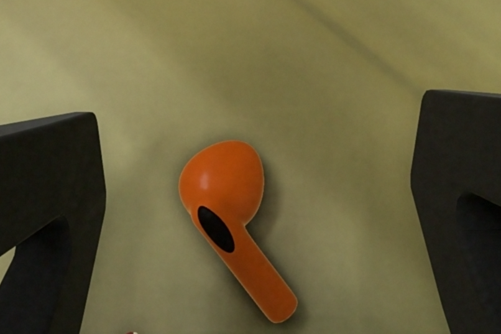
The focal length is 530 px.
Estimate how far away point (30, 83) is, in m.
0.11
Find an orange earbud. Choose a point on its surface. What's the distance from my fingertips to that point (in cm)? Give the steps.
Where the fingertips would meet: pixel (257, 146), depth ≈ 7.1 cm
Orange earbud: pixel (223, 209), depth ≈ 9.2 cm
Forward = object depth - fingertip depth = 9.2 - 7.1 = 2.1 cm
Right of the fingertips ≈ -0.5 cm
Down from the fingertips ≈ 1.3 cm
Total distance = sqrt(forward^2 + right^2 + down^2) = sqrt(2.1^2 + (-0.5)^2 + 1.3^2) = 2.5 cm
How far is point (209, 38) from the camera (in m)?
0.12
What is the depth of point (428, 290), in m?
0.10
